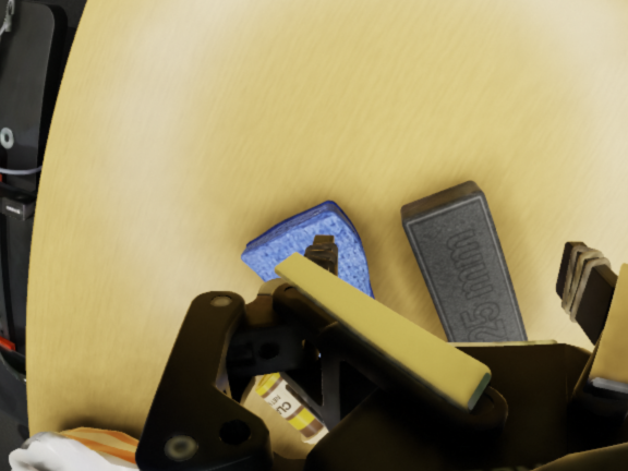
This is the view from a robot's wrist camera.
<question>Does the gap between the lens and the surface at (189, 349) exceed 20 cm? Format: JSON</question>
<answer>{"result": false}</answer>
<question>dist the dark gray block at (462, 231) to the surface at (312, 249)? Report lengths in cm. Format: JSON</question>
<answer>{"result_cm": 13.0}</answer>
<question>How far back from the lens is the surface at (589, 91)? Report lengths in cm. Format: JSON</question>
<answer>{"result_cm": 22.5}</answer>
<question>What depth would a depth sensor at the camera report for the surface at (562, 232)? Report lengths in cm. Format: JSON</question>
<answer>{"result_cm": 26.1}</answer>
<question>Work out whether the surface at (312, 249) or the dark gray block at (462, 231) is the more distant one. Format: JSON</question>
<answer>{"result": "dark gray block at (462, 231)"}</answer>
